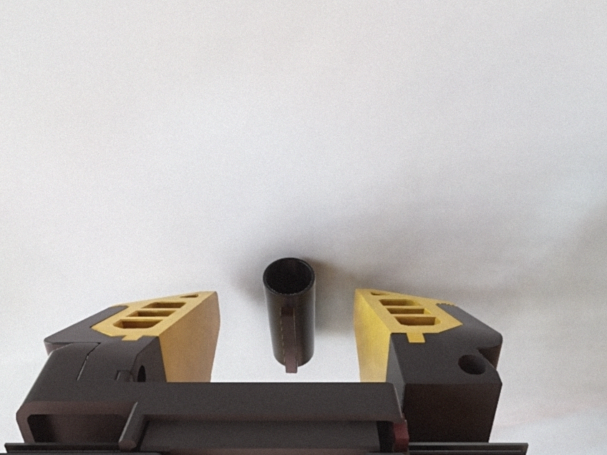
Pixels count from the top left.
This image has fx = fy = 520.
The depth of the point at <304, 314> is 170 millimeters.
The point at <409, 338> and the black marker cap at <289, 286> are 73 millimeters apart.
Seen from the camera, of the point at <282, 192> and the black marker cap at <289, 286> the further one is the black marker cap at <289, 286>.
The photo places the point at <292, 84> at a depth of 131 millimeters.
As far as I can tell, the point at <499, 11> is 119 millimeters from the camera.
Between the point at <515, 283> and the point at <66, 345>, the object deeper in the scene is the point at <515, 283>.
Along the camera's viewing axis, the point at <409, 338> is 115 millimeters out.
